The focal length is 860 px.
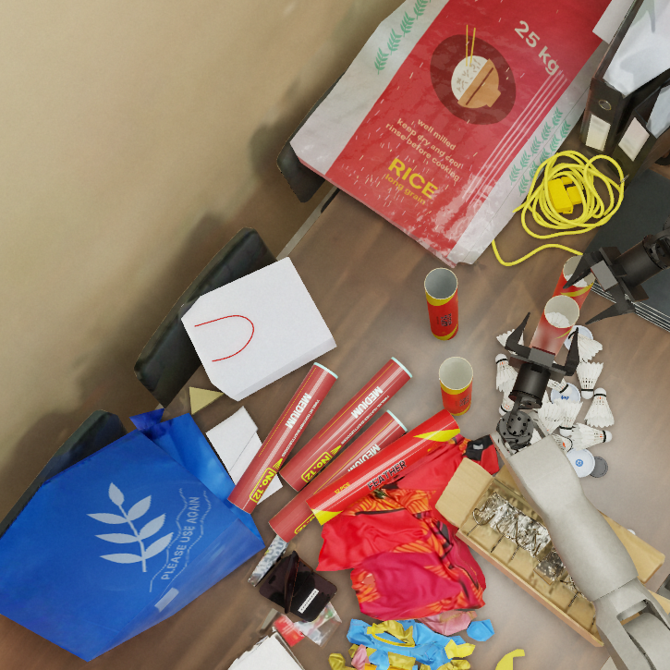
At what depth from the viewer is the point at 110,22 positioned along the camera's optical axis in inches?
57.97

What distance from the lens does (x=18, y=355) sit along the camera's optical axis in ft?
6.14

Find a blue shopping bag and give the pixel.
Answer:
(164,516)

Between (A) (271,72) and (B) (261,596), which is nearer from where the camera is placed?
(B) (261,596)

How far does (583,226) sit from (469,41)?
0.51 metres

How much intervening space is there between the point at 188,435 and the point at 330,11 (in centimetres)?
105.8

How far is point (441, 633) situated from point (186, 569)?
52.1cm

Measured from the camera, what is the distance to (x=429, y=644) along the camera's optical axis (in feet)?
5.60

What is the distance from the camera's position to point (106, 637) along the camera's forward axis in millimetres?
1629

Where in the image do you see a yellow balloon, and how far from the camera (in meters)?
(389, 643), 1.711 meters

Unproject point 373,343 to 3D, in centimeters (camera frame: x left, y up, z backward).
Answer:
(-8.4, -1.8, -187.1)

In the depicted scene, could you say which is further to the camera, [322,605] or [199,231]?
[199,231]

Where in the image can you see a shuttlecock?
[588, 370]

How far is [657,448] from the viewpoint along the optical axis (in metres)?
1.74

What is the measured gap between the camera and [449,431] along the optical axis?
1740 mm

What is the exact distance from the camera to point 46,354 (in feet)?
6.44

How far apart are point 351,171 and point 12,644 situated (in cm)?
126.5

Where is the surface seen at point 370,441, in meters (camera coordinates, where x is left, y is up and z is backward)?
(-0.072, -0.217, -1.764)

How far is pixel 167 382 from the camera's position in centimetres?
200.9

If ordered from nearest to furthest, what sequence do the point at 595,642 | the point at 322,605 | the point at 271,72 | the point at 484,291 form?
the point at 595,642 < the point at 322,605 < the point at 484,291 < the point at 271,72
